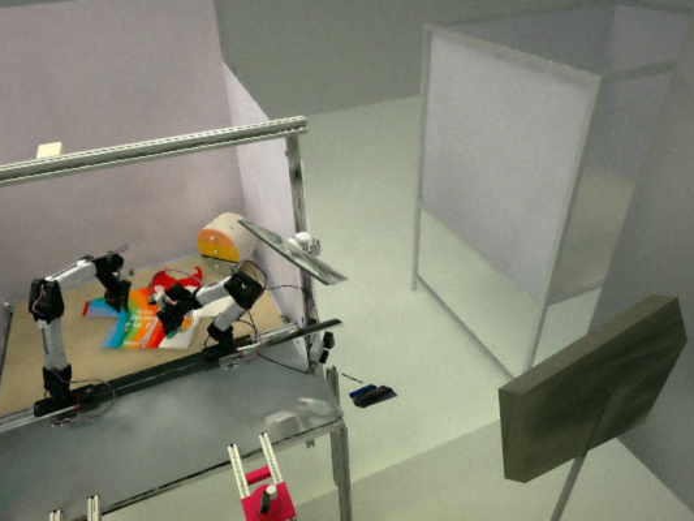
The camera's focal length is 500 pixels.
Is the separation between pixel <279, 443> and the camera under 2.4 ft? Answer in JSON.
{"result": false}

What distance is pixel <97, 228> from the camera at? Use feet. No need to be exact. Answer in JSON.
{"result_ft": 8}

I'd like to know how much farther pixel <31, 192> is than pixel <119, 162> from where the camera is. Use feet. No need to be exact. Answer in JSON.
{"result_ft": 3}

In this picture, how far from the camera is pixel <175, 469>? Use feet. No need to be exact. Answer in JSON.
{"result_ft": 5}

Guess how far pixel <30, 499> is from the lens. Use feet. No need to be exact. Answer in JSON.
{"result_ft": 5}

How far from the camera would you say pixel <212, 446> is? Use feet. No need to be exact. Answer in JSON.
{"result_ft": 5}

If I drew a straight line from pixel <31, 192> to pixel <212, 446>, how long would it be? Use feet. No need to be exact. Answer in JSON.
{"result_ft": 5}

